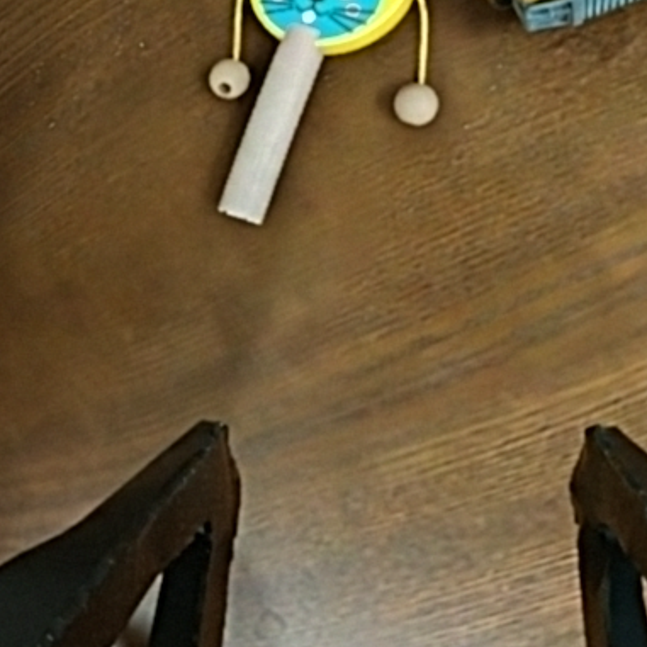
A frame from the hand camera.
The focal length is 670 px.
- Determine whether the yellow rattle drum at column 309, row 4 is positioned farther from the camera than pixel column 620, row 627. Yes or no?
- yes
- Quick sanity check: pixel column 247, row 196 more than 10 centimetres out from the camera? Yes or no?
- yes
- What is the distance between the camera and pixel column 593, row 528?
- 9.0 centimetres
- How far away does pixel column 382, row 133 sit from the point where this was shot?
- 18.8 centimetres
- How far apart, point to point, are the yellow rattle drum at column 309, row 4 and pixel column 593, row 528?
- 16.0 centimetres
